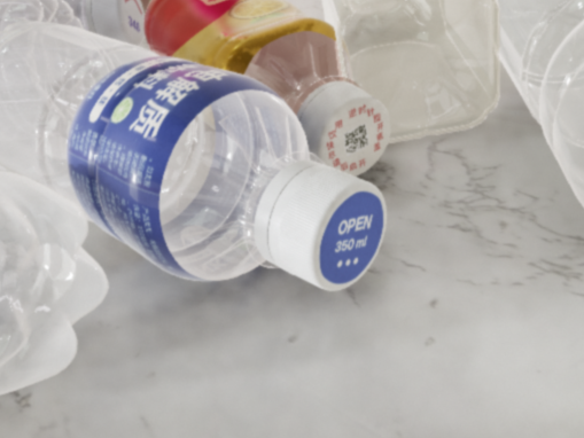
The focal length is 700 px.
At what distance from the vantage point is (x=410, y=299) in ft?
0.653

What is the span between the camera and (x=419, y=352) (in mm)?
183

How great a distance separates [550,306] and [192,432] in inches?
3.94

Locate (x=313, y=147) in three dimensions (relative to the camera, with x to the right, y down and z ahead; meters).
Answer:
(0.007, -0.024, 0.233)

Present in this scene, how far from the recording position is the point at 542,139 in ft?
0.834

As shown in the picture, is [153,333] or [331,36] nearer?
[153,333]

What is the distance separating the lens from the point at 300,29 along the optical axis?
0.252 meters

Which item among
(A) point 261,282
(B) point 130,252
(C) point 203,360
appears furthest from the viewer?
(B) point 130,252

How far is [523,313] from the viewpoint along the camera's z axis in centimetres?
18.8

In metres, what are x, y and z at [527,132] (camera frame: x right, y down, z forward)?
(0.089, -0.033, 0.259)

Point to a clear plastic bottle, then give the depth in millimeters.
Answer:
[43,99], 217 millimeters

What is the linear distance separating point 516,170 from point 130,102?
0.134 m

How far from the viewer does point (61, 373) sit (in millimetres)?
199

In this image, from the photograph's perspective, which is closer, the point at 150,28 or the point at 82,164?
the point at 82,164

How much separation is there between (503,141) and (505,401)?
12.0 centimetres

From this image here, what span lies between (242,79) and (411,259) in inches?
2.93

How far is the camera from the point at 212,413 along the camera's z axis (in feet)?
0.585

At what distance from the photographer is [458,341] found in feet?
0.603
